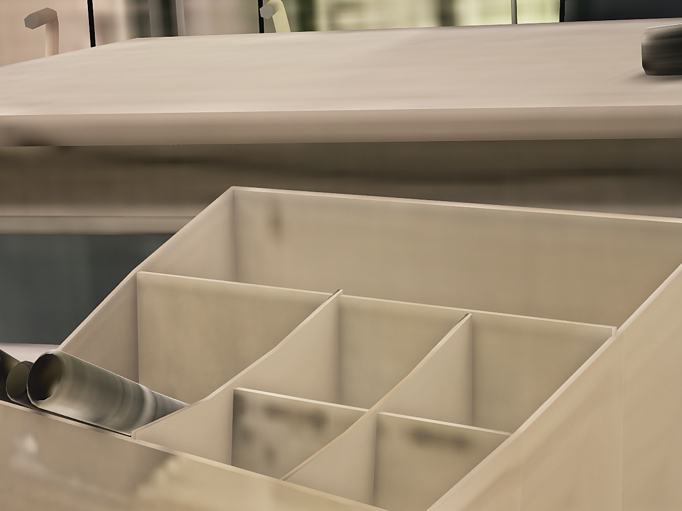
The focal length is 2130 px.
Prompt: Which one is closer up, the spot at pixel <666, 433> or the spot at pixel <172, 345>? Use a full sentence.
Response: Of the spot at pixel <666, 433> and the spot at pixel <172, 345>, the lower depth value goes to the spot at pixel <666, 433>.

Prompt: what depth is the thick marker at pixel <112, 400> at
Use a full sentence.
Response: The camera sees the thick marker at pixel <112, 400> at a depth of 679mm.

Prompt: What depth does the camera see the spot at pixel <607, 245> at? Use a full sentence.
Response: Looking through the camera, the spot at pixel <607, 245> is about 725mm away.

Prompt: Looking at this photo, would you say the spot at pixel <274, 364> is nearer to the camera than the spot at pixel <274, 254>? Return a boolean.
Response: true

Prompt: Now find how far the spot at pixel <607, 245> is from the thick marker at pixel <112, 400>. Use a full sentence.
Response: Measured point to point, the thick marker at pixel <112, 400> and the spot at pixel <607, 245> are 177mm apart.

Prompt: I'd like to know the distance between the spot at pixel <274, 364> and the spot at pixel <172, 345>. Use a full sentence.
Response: The direct distance between the spot at pixel <274, 364> and the spot at pixel <172, 345> works out to 88mm.

